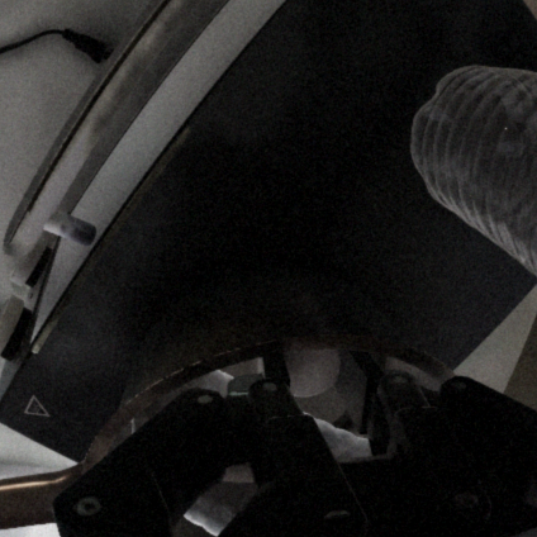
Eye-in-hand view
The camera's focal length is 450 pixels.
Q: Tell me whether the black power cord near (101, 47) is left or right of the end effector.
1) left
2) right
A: 1)
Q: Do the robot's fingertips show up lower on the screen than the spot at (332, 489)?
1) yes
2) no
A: 2)
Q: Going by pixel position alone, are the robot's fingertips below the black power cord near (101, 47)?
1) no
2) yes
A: 2)
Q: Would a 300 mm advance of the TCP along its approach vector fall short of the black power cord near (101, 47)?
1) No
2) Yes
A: 1)
